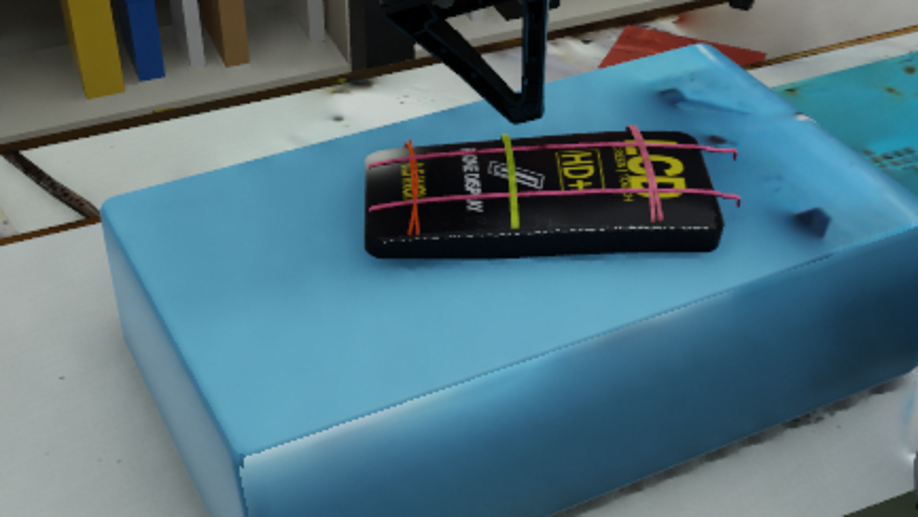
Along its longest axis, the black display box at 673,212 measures 15.7 centimetres.
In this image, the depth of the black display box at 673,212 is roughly 57.4 centimetres.
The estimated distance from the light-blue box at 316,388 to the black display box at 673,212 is 17.6 centimetres.
